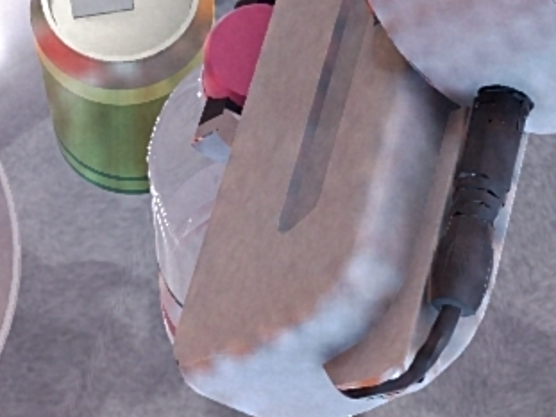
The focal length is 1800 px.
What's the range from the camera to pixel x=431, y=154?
approximately 0.363 meters

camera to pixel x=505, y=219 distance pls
approximately 0.369 meters

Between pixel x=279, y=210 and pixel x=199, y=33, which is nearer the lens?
pixel x=279, y=210

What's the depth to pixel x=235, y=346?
approximately 0.376 meters

